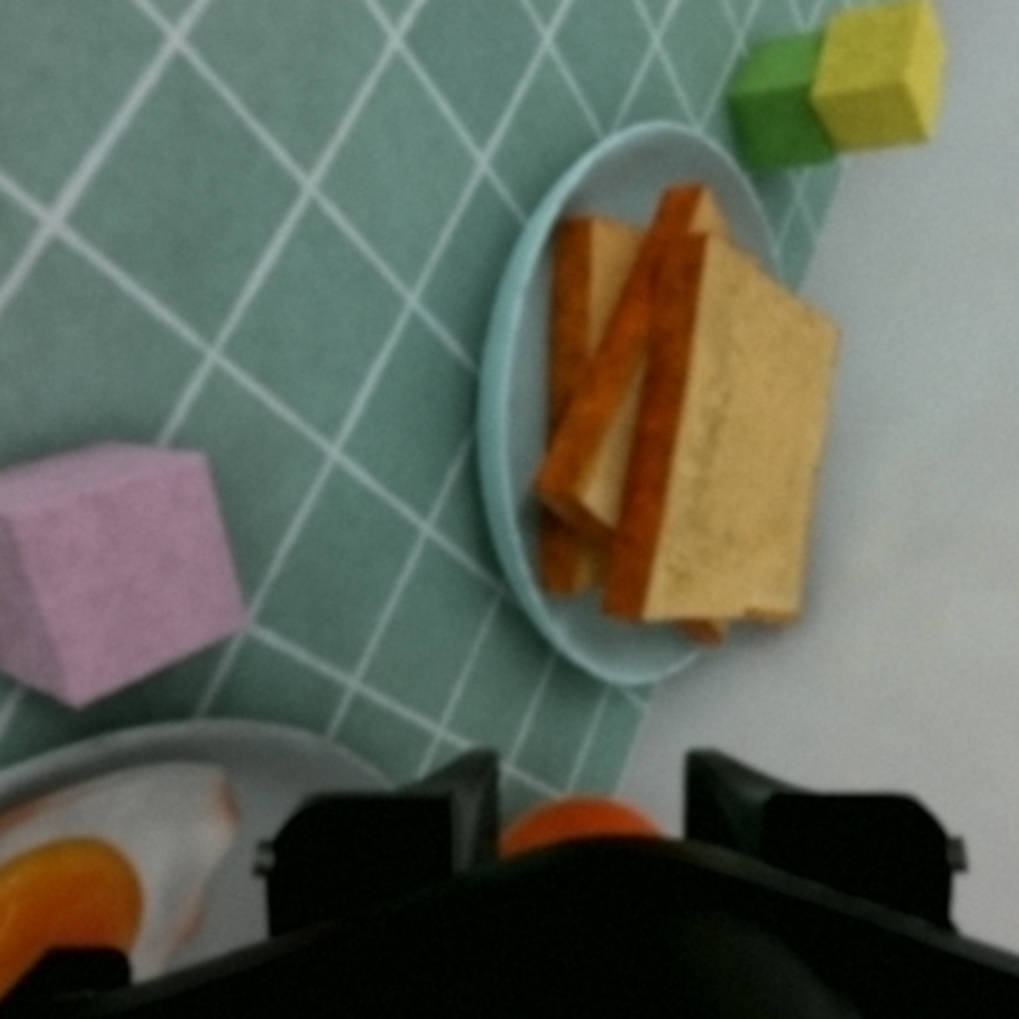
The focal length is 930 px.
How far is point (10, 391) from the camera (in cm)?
17.1
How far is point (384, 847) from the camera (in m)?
0.12
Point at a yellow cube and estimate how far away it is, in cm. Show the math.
Position in the image: (901, 90)
Edges: (814, 82), (942, 66)
Size in pixels = √((942 - 814)² + (82 - 66)²) = 129 px
Real size ≈ 4.7 cm
Distance from the camera = focal length × real size / size in pixels = 930 × 4.7 / 129 = 33.9 cm
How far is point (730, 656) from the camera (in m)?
0.37
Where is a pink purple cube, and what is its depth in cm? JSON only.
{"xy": [46, 613], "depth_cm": 14.7}
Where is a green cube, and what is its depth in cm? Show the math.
Position in the image: (773, 102)
Edges: (773, 40), (785, 168)
Size in pixels = √((785 - 773)² + (168 - 40)²) = 129 px
Real size ≈ 4.7 cm
Distance from the camera = focal length × real size / size in pixels = 930 × 4.7 / 129 = 33.9 cm
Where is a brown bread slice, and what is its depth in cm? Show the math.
Position in the image: (757, 438)
Edges: (698, 619), (757, 267)
Size in pixels = √((757 - 698)² + (619 - 267)²) = 357 px
Real size ≈ 11.0 cm
Distance from the camera = focal length × real size / size in pixels = 930 × 11.0 / 357 = 28.7 cm
